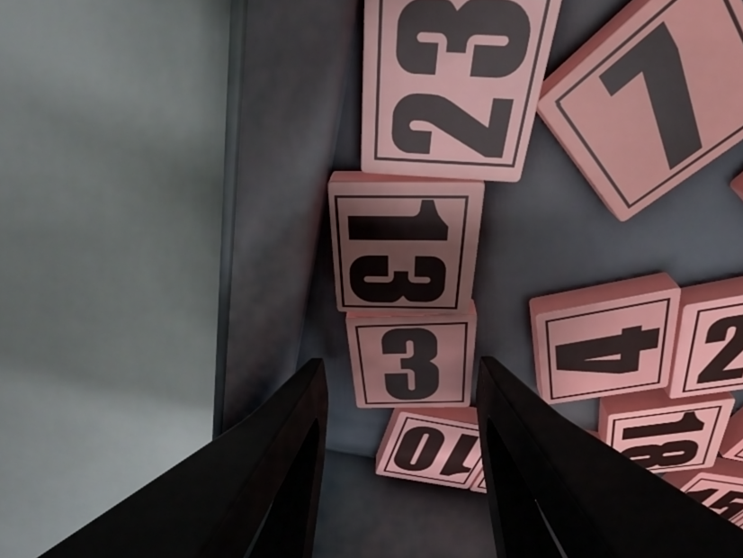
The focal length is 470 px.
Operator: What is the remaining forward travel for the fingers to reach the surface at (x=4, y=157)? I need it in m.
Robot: 0.013 meters
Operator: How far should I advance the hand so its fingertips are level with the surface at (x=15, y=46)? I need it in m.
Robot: 0.013 meters
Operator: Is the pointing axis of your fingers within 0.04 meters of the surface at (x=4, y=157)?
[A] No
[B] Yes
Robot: [A]
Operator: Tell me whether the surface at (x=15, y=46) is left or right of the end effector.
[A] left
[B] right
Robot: [A]
